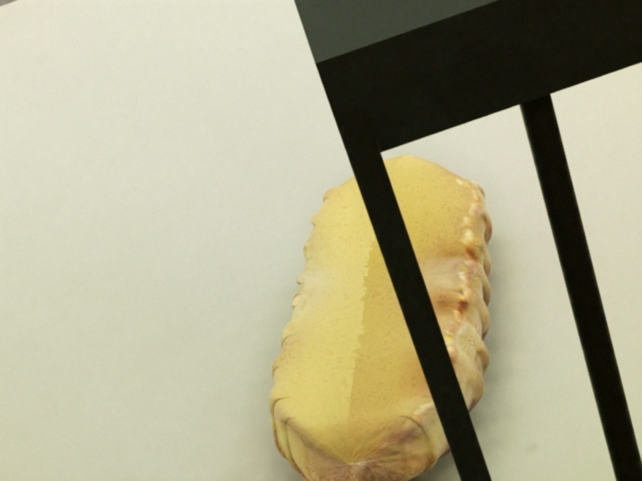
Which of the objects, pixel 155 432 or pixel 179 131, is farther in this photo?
pixel 179 131

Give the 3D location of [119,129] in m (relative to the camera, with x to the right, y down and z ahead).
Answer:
(-0.089, -0.049, 1.026)

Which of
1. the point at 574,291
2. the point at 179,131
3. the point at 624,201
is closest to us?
the point at 574,291

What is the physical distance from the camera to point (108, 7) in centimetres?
109.3

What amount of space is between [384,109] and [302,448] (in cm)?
46.8

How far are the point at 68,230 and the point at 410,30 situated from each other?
0.652 m

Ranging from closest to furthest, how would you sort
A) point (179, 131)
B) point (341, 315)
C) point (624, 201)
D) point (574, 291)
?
1. point (574, 291)
2. point (341, 315)
3. point (624, 201)
4. point (179, 131)

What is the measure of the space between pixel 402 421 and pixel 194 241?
0.192 m

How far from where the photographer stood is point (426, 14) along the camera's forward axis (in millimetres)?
348

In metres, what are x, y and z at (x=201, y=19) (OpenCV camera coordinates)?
(-0.054, -0.101, 1.068)

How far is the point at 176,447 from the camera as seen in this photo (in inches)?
34.63

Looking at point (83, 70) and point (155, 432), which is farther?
point (83, 70)

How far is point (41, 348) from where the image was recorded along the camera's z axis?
93.8 centimetres

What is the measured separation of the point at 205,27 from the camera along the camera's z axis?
106.2 cm

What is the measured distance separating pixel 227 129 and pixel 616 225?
0.191 metres

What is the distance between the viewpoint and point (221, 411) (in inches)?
34.91

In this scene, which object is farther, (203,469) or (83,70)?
(83,70)

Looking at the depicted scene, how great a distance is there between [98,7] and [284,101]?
0.133 metres

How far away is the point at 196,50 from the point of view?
105.2 cm

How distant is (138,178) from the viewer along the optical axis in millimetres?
998

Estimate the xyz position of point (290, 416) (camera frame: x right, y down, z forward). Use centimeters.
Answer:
(-1.1, 6.1, 81.2)

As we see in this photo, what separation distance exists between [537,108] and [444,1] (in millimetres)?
27

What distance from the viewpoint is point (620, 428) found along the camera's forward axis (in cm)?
40.3
